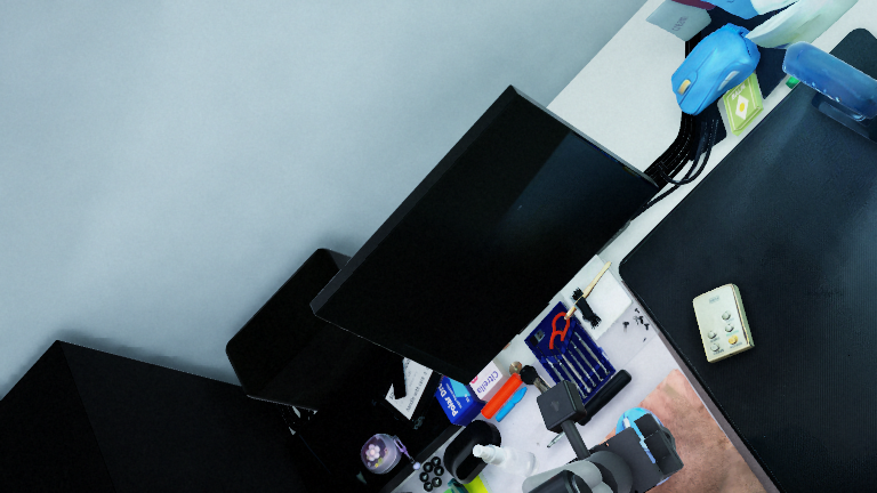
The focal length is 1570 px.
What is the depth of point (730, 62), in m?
1.78
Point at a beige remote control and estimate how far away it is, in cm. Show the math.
Location: (722, 320)
Edges: (713, 290), (731, 355)
Span in pixels = sqrt((731 - 713)^2 + (355 - 290)^2) = 67 px
Physical span: about 7.9 cm
Distance from the camera = focal length * physical span / span in pixels = 1570 * 7.9 / 67 = 185.1 cm
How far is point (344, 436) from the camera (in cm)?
202.5
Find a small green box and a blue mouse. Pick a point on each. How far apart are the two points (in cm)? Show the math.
Small green box: at (740, 102), depth: about 179.4 cm
Blue mouse: at (727, 43), depth: about 178.4 cm
Gap across the image: about 6.7 cm
Depth gap = 179.4 - 178.4 = 1.0 cm
Total distance = sqrt(gap across the image^2 + depth gap^2) = sqrt(6.7^2 + 1.0^2) = 6.8 cm
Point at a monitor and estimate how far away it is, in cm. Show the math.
Location: (505, 225)
Edges: (390, 350), (587, 135)
Span in pixels = sqrt((587 - 390)^2 + (350 - 135)^2) = 292 px
Physical span: about 33.3 cm
Distance from the camera = focal length * physical span / span in pixels = 1570 * 33.3 / 292 = 179.0 cm
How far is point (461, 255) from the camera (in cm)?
173.0
